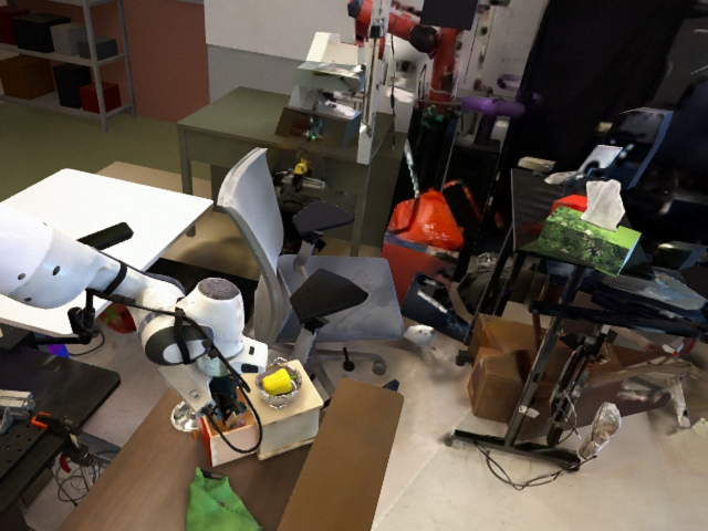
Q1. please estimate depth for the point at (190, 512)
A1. I'd estimate 3.2 ft.

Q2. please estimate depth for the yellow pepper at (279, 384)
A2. I'd estimate 3.6 ft.

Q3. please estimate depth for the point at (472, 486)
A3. I'd estimate 6.3 ft.

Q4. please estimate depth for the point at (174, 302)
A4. I'd estimate 3.0 ft.

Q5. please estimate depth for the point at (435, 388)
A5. I'd estimate 7.5 ft.

